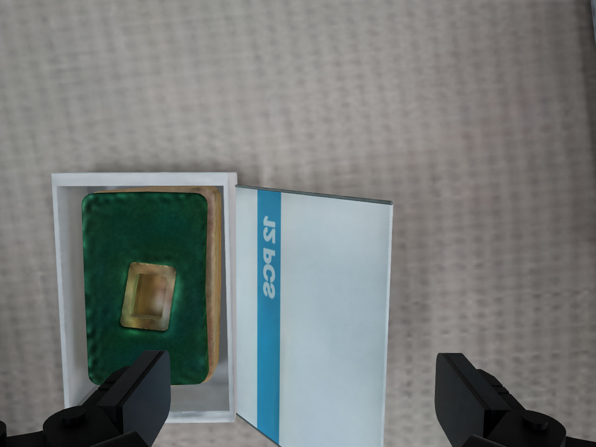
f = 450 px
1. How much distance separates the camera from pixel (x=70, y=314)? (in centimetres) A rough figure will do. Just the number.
24
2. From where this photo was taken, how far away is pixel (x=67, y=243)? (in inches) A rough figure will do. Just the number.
9
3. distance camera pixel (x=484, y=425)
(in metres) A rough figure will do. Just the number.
0.10
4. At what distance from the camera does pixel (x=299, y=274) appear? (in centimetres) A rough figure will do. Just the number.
19
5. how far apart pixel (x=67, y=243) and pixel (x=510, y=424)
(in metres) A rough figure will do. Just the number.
0.22
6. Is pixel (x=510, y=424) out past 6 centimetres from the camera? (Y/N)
Y
